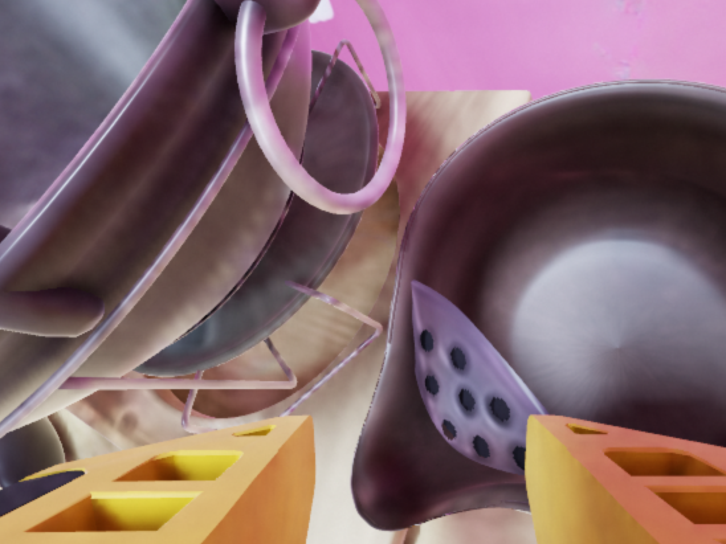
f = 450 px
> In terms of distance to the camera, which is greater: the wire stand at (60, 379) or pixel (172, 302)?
Pixel (172, 302) is farther.
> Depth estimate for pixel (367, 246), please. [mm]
Roughly 231 mm.
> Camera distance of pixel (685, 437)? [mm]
Its depth is about 132 mm.
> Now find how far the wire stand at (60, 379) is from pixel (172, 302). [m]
About 0.027 m apart.
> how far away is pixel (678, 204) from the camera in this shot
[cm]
13.9 cm from the camera.
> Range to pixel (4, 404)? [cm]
Somewhere near 9.2 cm.
